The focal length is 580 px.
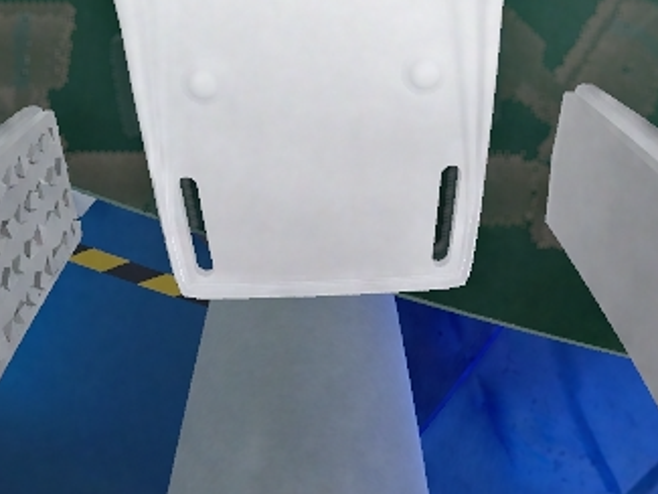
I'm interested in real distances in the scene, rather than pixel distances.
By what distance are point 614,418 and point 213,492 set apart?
1.168 feet

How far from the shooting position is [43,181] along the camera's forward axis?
8.2cm

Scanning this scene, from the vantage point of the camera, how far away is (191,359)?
1168 mm

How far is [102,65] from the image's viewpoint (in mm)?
106

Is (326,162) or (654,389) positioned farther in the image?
(326,162)

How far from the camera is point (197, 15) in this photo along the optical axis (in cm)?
9.7

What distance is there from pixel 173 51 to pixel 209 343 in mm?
357

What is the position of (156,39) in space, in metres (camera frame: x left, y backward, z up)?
(0.032, -0.098, 0.038)

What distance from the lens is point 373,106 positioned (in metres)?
0.11

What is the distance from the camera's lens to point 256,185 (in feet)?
0.38

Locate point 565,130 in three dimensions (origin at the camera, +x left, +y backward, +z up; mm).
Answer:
(-39, -87, 18)

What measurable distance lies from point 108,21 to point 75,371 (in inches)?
49.36

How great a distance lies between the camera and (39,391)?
1.24 m

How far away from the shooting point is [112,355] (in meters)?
1.16

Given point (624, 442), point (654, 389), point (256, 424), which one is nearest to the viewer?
point (654, 389)

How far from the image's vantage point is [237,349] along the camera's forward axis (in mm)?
398

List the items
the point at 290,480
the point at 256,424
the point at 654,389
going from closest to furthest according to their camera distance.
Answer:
the point at 654,389, the point at 290,480, the point at 256,424

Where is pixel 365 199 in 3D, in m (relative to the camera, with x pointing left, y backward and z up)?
(-0.008, -0.119, 0.010)

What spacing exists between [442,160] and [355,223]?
23mm

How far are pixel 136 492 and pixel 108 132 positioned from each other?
1.60 m

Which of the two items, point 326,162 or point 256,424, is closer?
point 326,162

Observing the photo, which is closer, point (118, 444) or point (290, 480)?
point (290, 480)
